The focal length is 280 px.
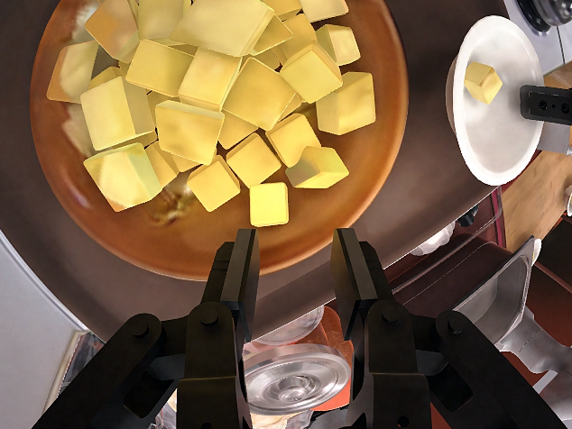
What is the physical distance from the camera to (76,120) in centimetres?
10.6

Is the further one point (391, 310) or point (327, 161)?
point (327, 161)

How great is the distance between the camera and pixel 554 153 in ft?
1.336

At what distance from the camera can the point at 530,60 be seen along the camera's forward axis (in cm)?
10.1

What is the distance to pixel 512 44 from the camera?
0.099 metres

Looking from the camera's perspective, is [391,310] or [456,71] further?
[456,71]

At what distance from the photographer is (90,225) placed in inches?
4.67

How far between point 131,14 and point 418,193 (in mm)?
201

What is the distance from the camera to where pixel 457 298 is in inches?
12.57

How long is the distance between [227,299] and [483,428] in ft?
0.261

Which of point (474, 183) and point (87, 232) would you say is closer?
point (87, 232)

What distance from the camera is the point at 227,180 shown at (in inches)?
5.05

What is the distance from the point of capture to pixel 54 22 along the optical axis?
0.074 metres

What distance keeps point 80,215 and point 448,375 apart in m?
0.171

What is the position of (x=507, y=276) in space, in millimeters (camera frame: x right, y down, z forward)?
(404, 113, 383)

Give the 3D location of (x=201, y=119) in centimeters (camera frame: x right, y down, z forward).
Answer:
(-3.3, -3.8, 10.2)
